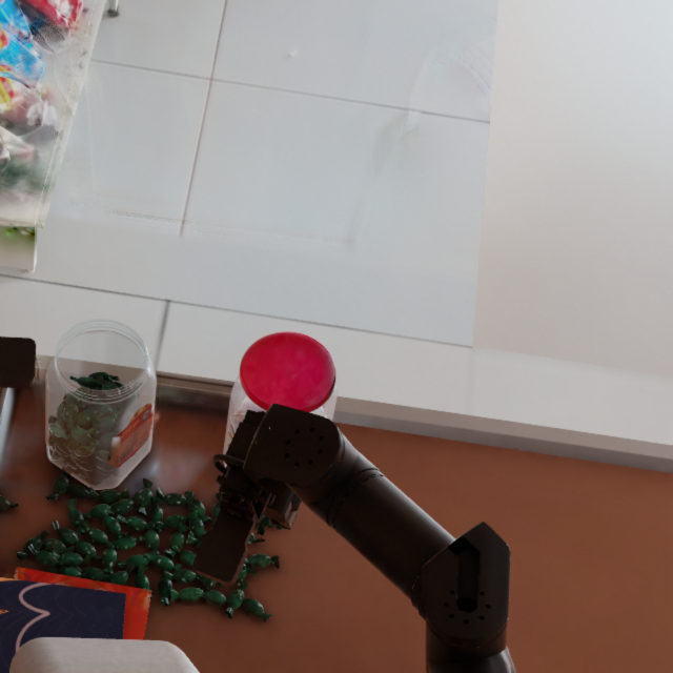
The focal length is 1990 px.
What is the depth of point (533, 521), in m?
2.486
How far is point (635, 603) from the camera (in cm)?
243.2
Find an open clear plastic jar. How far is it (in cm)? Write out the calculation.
Pixel: (74, 414)
Opposite edges: (100, 318), (100, 489)
Size in pixels = 489 - 318 = 171 px
True size ≈ 21.7 cm
Depth = focal length × true size / size in pixels = 1990 × 21.7 / 171 = 252.5 cm
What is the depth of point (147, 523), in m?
2.408
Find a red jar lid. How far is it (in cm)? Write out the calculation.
Pixel: (300, 371)
Opposite edges: (239, 370), (336, 372)
Size in pixels = √((336 - 239)² + (372 - 370)²) = 97 px
True size ≈ 11.3 cm
Depth = focal length × true size / size in pixels = 1990 × 11.3 / 97 = 231.8 cm
